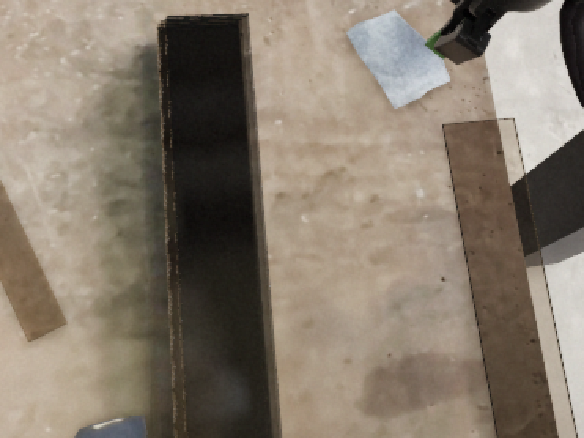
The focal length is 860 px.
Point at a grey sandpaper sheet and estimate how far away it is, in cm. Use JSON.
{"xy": [394, 48], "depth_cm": 100.8}
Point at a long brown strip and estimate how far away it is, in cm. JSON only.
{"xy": [524, 388], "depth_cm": 92.6}
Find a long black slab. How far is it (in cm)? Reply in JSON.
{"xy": [219, 107], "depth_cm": 90.0}
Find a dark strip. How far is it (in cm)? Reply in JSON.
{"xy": [177, 348], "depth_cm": 83.5}
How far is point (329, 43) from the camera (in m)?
1.01
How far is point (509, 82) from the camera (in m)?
1.90
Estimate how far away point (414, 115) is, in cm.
100.0
